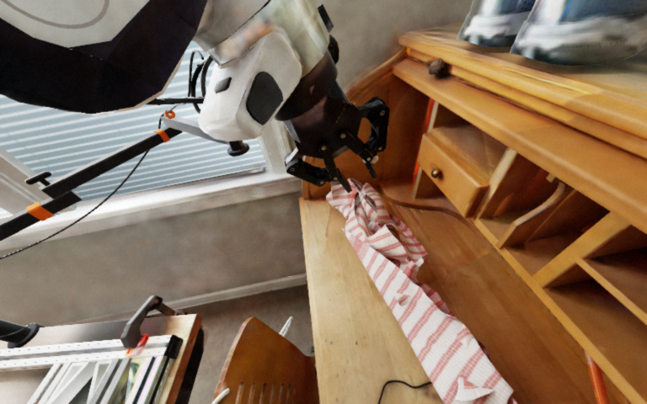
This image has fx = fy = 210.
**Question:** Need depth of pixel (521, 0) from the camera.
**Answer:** 264mm.

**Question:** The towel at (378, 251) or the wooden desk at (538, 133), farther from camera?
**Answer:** The towel.

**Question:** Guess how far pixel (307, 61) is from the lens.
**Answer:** 156mm.

